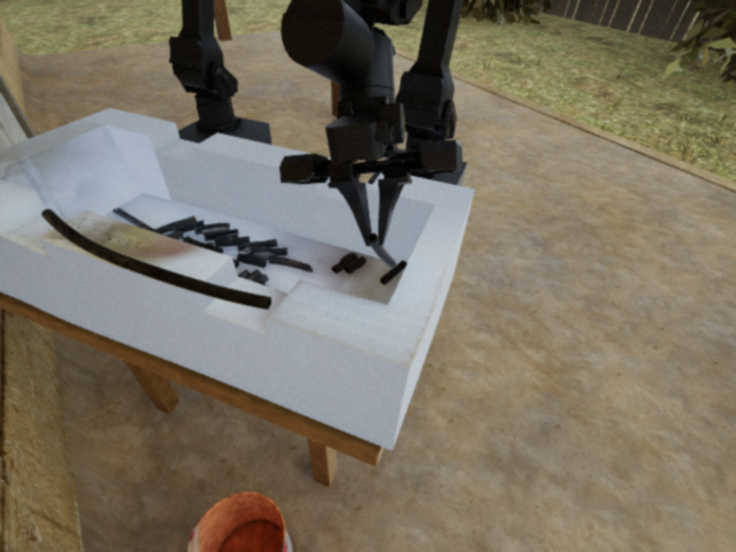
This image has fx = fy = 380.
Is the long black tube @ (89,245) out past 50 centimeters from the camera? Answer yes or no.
no
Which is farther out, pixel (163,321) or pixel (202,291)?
pixel (163,321)
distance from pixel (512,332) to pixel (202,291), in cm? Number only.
84.0
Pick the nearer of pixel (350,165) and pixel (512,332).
pixel (350,165)
